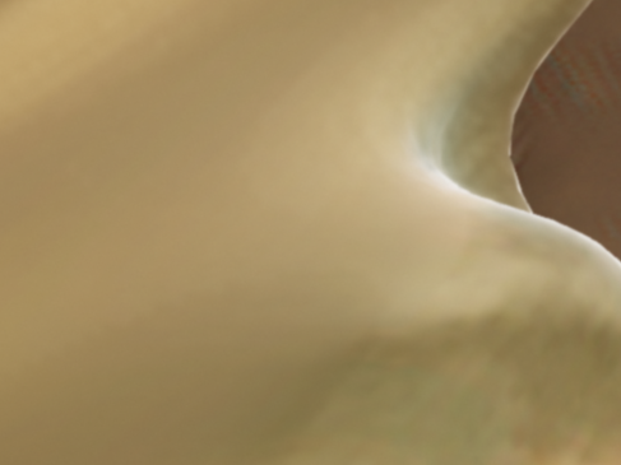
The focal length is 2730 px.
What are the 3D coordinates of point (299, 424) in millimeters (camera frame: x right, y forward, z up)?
(-1, 350, -25)

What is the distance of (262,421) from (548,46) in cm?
13.3

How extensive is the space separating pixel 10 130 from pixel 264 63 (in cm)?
4.2

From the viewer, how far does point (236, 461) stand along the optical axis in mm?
345

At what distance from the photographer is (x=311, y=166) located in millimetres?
402

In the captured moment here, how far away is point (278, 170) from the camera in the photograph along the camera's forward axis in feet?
1.31

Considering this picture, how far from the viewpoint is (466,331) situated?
1.196 ft

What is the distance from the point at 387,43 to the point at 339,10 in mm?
11

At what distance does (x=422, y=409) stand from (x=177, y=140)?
7.3 centimetres

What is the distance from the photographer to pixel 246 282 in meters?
0.38

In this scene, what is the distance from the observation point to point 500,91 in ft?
1.50

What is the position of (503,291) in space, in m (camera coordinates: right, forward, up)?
(0.026, 0.372, -0.008)

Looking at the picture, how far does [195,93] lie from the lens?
41.7 centimetres

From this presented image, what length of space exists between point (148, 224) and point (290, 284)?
0.03 metres

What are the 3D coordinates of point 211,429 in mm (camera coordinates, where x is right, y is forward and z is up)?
(-13, 351, -25)

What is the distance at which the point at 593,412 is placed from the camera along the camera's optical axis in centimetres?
36.6

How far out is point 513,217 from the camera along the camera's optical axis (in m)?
0.40

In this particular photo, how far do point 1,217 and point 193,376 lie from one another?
0.151 feet
